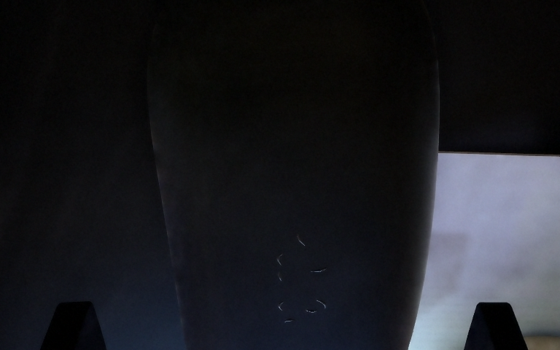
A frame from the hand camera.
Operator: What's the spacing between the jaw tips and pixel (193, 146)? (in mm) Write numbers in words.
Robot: Forty-two millimetres
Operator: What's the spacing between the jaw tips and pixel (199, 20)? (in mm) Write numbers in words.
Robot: Sixty-seven millimetres
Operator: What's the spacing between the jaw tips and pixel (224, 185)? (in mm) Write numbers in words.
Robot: Thirty-one millimetres
